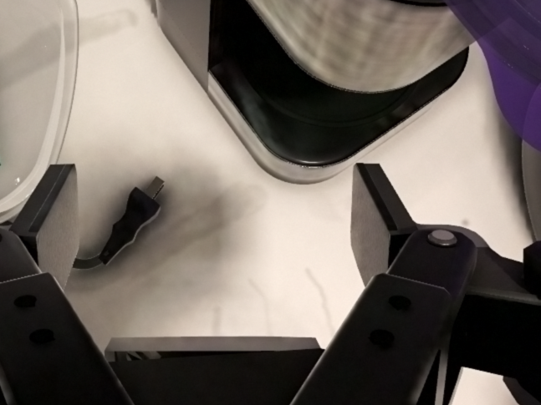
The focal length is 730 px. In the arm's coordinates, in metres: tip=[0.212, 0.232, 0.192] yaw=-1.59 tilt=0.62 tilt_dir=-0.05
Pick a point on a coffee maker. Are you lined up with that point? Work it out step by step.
Coffee maker: pixel (294, 58)
Going straight down, the gripper lands at: (206, 284)
Gap right in the picture ~ 0.032 m
Gap up in the picture ~ 0.070 m
Picture right, in the arm's axes = (cos(yaw), sin(yaw)) = (cos(-1.59), sin(-1.59)) = (-0.019, -1.000)
Picture up, in the arm's axes = (-sin(yaw), cos(yaw)) = (1.000, -0.019)
Move = gap right * picture right + gap up * picture up = 0.032 * (-0.019, -1.000) + 0.070 * (1.000, -0.019) = (0.069, -0.033) m
Target = tip + move = (0.212, 0.232) + (0.069, -0.033) = (0.281, 0.199) m
Length of the move = sqrt(0.069**2 + (-0.033)**2) = 0.076 m
Lined up (within 0.02 m)? 0.076 >= 0.02, so no
